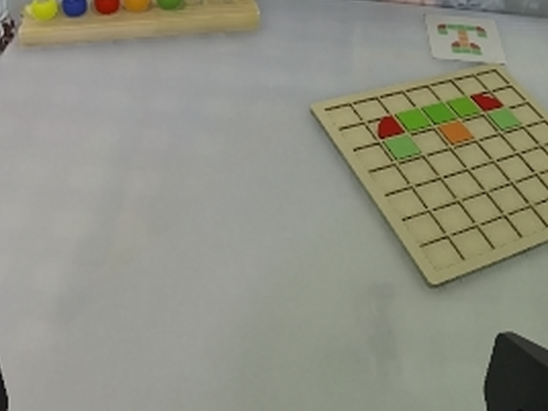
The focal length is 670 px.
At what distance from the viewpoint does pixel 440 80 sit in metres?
0.652

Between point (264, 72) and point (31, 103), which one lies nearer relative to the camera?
point (31, 103)

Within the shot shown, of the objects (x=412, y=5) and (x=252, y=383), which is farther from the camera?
(x=412, y=5)

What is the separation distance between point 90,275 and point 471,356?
0.917 ft

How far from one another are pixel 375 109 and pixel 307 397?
0.975 feet

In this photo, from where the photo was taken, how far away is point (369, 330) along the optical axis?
0.466 metres

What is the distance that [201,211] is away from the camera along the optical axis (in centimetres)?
53.2

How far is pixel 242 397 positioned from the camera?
427mm

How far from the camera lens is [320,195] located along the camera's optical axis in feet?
1.807

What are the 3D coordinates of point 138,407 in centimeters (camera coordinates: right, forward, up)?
(-8.6, 41.6, -13.1)

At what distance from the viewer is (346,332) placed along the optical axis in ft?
1.523

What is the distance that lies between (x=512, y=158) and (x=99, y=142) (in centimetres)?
37.1

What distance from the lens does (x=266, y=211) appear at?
536 mm

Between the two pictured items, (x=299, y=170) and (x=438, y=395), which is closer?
(x=438, y=395)

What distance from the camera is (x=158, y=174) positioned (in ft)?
1.827

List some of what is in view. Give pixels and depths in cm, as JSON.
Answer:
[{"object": "pattern card", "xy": [452, 31], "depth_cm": 72.5}, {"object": "wooden bead rack", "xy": [201, 17], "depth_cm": 68.5}, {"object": "wooden mosaic board", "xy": [481, 183], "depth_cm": 55.8}]

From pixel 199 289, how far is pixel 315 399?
0.118 m

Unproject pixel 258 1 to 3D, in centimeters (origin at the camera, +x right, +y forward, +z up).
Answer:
(-1.7, 75.2, 23.5)
